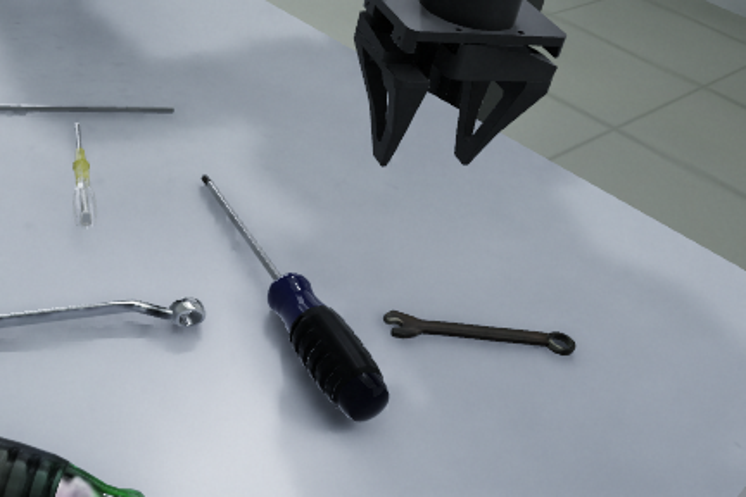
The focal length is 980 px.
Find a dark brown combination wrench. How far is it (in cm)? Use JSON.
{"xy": [406, 321], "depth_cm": 62.6}
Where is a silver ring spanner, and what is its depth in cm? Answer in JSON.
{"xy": [35, 318], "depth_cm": 55.2}
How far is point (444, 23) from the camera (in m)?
0.53
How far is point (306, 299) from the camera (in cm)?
58.5
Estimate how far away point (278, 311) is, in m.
0.60
